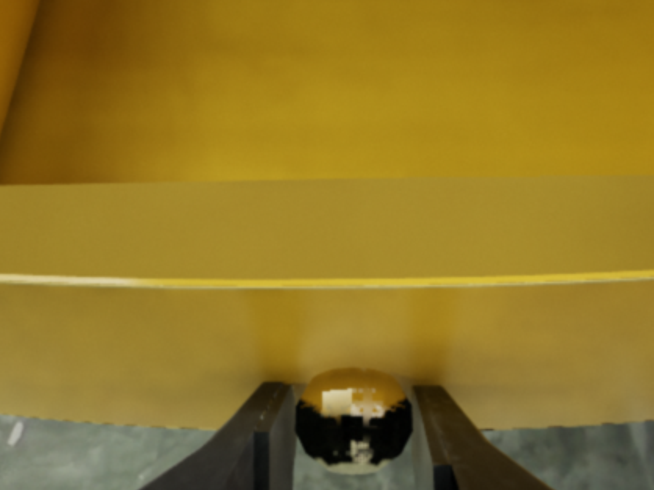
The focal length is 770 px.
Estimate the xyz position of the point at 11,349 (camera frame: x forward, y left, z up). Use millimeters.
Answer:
(137, 55, -18)

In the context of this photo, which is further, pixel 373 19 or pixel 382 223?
pixel 373 19

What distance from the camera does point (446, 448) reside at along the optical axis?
106 mm

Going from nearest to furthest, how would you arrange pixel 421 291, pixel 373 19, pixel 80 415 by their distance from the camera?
pixel 421 291, pixel 80 415, pixel 373 19

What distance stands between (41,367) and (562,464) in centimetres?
18.9

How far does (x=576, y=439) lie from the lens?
0.887ft

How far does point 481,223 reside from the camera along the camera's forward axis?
11.0cm

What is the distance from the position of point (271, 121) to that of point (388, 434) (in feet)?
0.37

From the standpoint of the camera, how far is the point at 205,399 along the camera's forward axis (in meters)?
0.16

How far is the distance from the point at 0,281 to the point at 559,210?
0.267 ft

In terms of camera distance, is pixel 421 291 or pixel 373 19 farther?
pixel 373 19

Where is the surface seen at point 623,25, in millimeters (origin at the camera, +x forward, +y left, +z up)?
(224, -89, 66)

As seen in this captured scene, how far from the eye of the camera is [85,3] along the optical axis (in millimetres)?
243

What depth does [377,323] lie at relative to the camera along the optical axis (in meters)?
0.12

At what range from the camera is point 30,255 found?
113 millimetres

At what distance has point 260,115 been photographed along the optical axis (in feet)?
0.71

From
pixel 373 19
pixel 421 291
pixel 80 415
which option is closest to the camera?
pixel 421 291

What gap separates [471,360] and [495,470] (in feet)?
0.12

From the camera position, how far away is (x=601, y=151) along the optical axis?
8.05 inches

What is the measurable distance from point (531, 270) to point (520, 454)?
18.1 cm

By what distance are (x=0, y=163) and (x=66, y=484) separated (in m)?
0.12

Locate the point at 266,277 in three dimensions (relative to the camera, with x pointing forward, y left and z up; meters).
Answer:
(0.109, 0.008, -0.005)

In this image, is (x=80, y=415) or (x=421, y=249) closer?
(x=421, y=249)
